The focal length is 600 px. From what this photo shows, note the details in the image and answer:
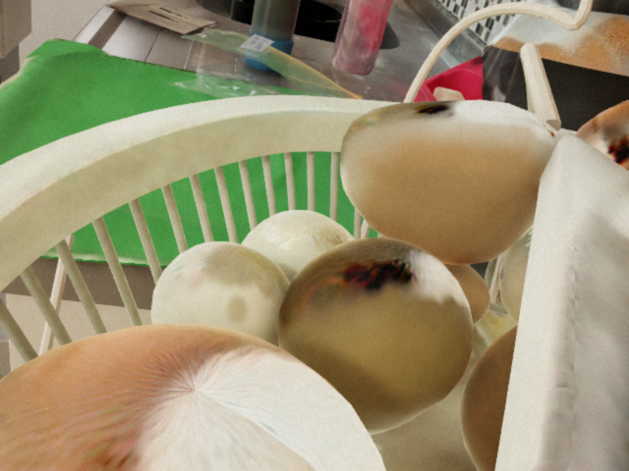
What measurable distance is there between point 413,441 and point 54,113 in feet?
1.36

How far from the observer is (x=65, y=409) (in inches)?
3.08

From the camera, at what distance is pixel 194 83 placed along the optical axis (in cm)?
62.7

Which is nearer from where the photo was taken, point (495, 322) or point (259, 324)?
point (259, 324)

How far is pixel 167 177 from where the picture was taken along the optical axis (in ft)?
0.64

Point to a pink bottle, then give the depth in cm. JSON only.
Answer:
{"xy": [354, 43], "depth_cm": 75.9}

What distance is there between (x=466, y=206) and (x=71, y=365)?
150 mm

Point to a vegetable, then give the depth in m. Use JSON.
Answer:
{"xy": [489, 183], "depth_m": 0.198}

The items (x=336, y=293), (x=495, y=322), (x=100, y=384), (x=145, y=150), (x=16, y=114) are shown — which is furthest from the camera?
(x=16, y=114)

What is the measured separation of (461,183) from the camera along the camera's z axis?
19.9 centimetres

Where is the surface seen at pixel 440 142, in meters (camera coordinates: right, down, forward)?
(0.041, -0.030, 0.193)

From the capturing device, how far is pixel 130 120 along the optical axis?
7.35 inches

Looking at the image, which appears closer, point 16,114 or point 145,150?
point 145,150

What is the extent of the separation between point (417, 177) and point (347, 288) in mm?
74

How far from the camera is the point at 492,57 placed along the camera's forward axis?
50.1 centimetres

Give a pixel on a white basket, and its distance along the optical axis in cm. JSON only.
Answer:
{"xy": [235, 131], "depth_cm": 21.7}

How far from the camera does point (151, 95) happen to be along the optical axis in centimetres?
57.6

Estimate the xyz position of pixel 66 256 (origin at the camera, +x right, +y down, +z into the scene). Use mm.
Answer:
(-68, 6, 165)

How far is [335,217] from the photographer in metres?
0.27

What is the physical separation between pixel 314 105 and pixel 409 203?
6.7 centimetres

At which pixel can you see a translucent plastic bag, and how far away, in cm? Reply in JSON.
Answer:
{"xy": [302, 80], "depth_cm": 62.9}
